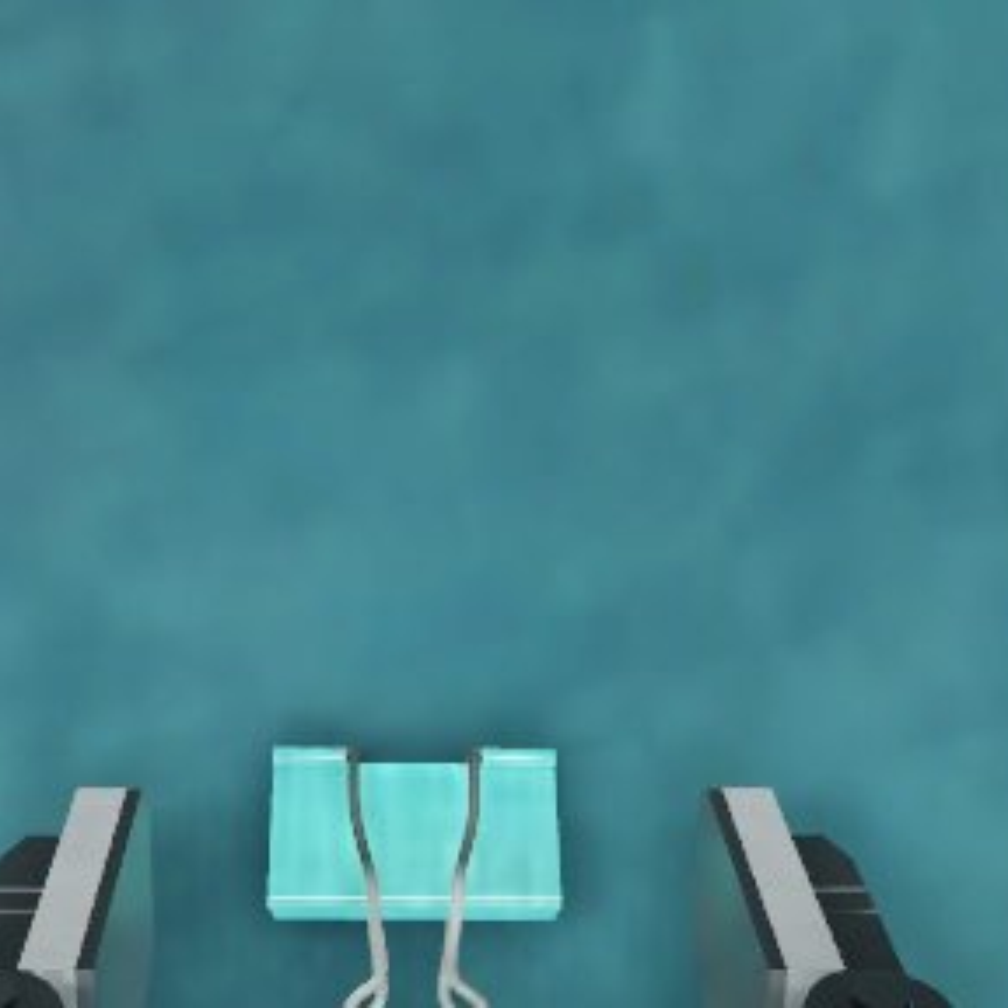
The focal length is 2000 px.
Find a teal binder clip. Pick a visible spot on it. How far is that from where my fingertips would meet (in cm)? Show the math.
Where the fingertips would meet: pixel (424, 877), depth: about 20.9 cm
Teal binder clip: pixel (411, 831), depth: about 21.9 cm
Ahead = object depth - fingertip depth = 21.9 - 20.9 = 1.0 cm
Right of the fingertips: about -0.1 cm
Down from the fingertips: about -0.3 cm
Distance = sqrt(ahead^2 + right^2 + down^2) = sqrt(1.0^2 + (-0.1)^2 + (-0.3)^2) = 1.0 cm
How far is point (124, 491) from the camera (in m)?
0.22
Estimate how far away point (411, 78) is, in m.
0.22
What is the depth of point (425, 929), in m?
0.23
